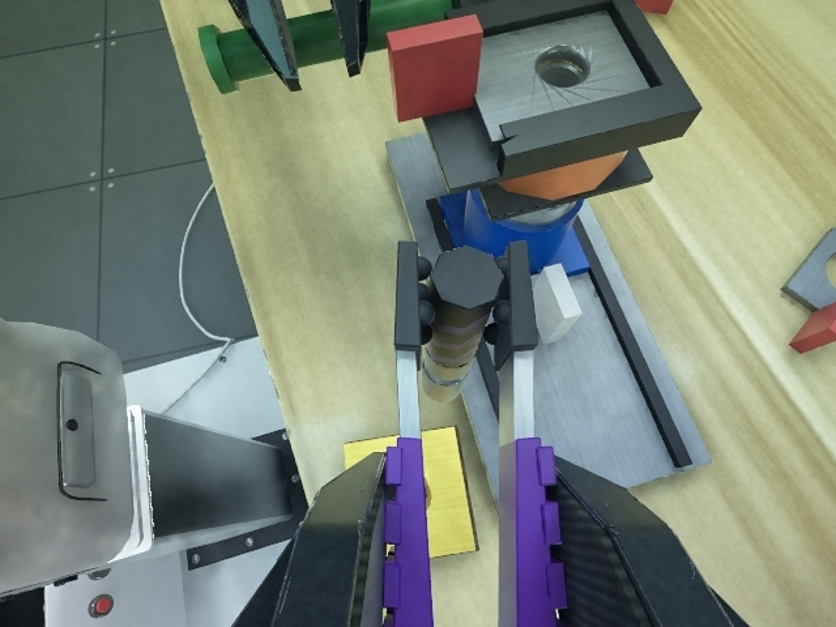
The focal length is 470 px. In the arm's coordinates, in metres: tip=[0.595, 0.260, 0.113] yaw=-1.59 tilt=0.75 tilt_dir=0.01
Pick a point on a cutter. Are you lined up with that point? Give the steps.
Cutter: at (443, 370)
Going straight down, the gripper lands at: (444, 477)
Gap right in the picture ≈ -0.002 m
Gap up in the picture ≈ 0.021 m
Picture right, in the arm's axes = (cos(yaw), sin(yaw)) = (cos(-1.59), sin(-1.59)) = (-0.019, -1.000)
Picture up, in the arm's axes = (-sin(yaw), cos(yaw)) = (1.000, -0.019)
Move = gap right × picture right + gap up × picture up = -0.002 × (-0.019, -1.000) + 0.021 × (1.000, -0.019) = (0.021, 0.002) m
Target = tip + move = (0.595, 0.260) + (0.021, 0.002) = (0.616, 0.262) m
Length of the move = √(0.021² + 0.002²) = 0.021 m
Lined up (within 0.02 m)? 0.021 ≥ 0.02, so no
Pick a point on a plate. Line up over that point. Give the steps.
Plate: at (498, 92)
Going straight down, the gripper lands at: (444, 477)
Gap right in the picture ≈ 0.016 m
Gap up in the picture ≈ 0.109 m
Picture right, in the arm's axes = (cos(yaw), sin(yaw)) = (cos(-1.59), sin(-1.59)) = (-0.019, -1.000)
Picture up, in the arm's axes = (-sin(yaw), cos(yaw)) = (1.000, -0.019)
Move = gap right × picture right + gap up × picture up = 0.016 × (-0.019, -1.000) + 0.109 × (1.000, -0.019) = (0.109, -0.018) m
Target = tip + move = (0.595, 0.260) + (0.109, -0.018) = (0.704, 0.242) m
Length of the move = √(0.109² + (-0.018)²) = 0.110 m
Already lined up (within 0.02 m)? 0.110 ≥ 0.02, so no
